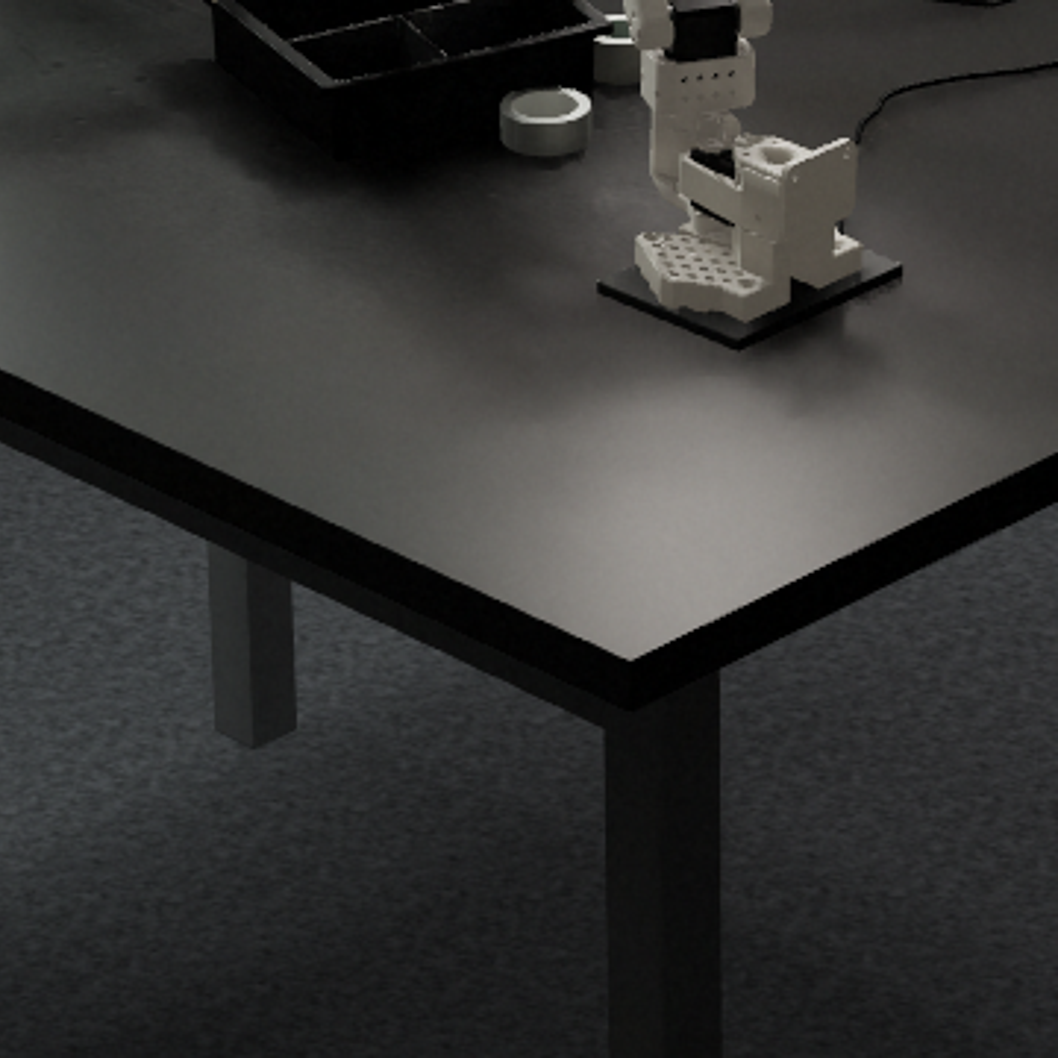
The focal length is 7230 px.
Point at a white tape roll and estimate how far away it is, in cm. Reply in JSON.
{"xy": [530, 121], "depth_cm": 376.2}
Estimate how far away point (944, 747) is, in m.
4.679
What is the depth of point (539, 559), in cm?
336.9
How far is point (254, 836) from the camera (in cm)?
461.7
